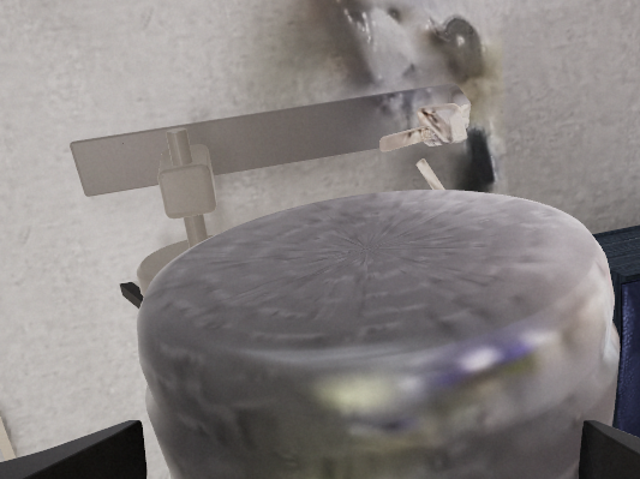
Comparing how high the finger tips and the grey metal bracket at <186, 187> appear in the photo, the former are lower.
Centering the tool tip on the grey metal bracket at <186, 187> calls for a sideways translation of 7.1 centimeters left.
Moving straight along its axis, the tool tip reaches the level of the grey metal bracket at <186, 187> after 16.3 centimeters.
